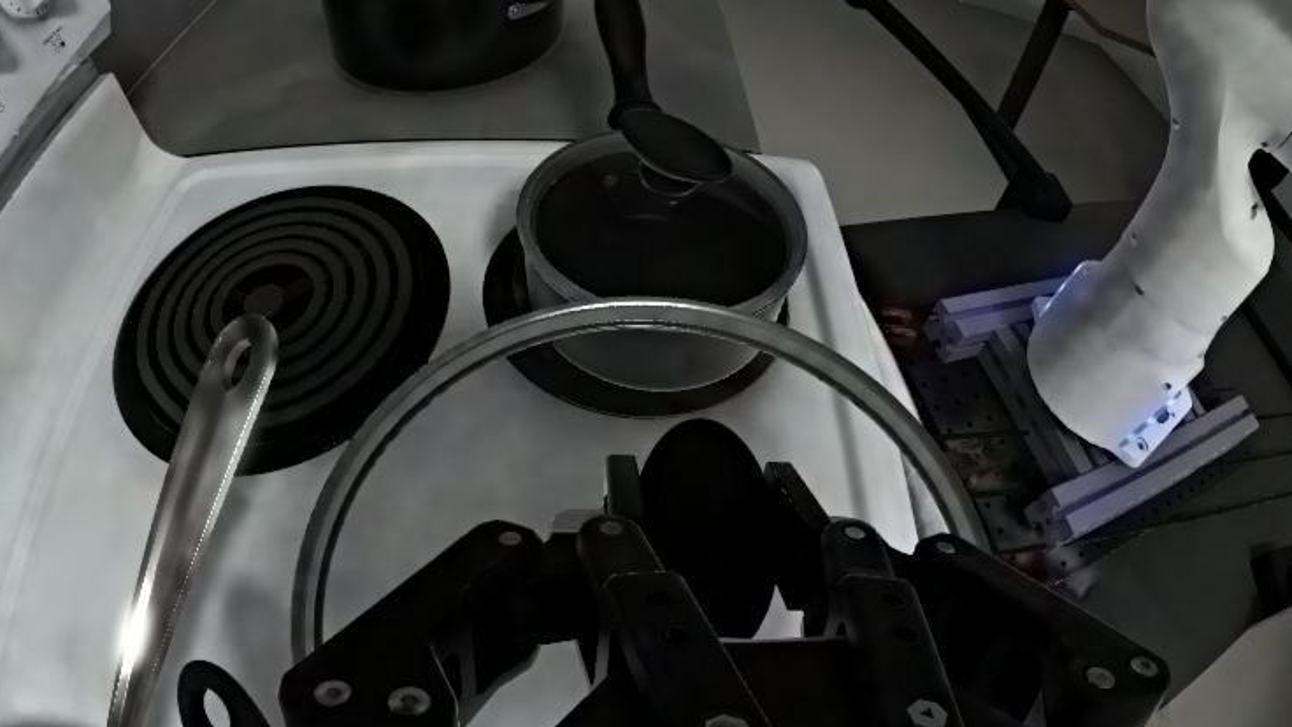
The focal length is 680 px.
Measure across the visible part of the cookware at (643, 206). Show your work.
True span ≈ 15.0 cm
Edges: (517, 199), (803, 217)
Span in the image = sqrt((803 - 517)^2 + (217 - 199)^2) = 287 px
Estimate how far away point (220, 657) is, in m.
0.27
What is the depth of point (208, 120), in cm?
50.4
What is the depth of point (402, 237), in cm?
43.3
